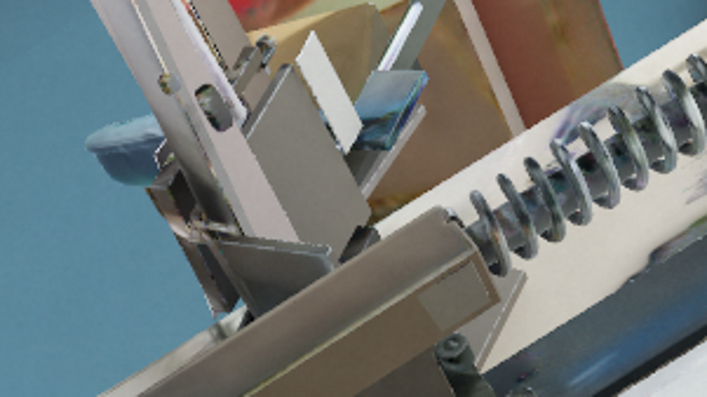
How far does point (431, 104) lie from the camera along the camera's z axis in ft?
4.997

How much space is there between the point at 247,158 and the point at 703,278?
188 mm

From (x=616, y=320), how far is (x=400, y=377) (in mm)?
128

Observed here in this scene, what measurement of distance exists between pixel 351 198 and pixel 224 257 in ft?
0.305

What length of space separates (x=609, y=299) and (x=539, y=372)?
1.71 inches

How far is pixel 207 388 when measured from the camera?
25.78 inches

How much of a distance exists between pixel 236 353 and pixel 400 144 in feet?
0.804

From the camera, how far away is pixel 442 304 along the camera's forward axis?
2.172ft

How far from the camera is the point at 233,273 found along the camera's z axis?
2.534 feet

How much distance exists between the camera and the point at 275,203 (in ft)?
2.554

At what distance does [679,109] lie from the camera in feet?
2.223

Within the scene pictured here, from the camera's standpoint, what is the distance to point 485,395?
2.442 ft

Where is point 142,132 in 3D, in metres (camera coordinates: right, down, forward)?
(-0.100, -0.031, 0.899)

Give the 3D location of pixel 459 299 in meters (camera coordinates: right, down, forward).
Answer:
(0.037, 0.035, 0.664)

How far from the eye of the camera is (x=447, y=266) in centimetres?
65.5

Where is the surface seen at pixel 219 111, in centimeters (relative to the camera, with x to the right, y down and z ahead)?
(-5.0, -3.2, 71.2)

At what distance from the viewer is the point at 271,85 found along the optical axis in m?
0.791

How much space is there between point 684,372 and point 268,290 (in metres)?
0.188
